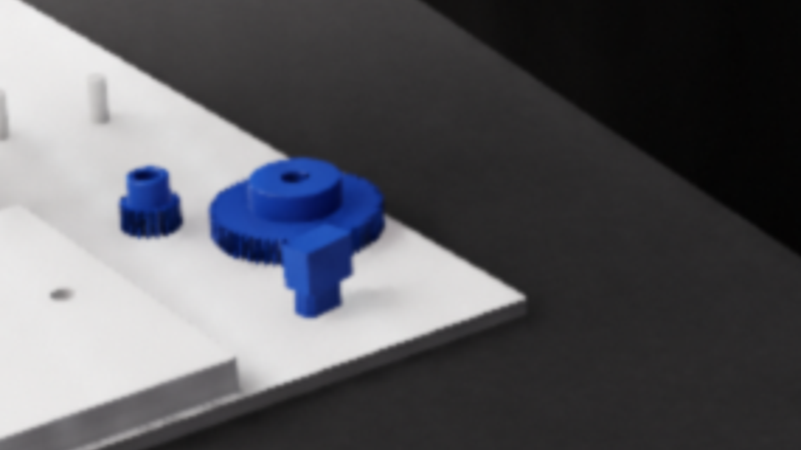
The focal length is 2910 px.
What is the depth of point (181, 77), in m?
1.20
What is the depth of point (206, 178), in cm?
108.5
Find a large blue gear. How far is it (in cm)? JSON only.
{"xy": [313, 187], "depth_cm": 102.4}
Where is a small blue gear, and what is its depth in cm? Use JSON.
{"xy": [153, 212], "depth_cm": 103.5}
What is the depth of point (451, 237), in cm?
104.4
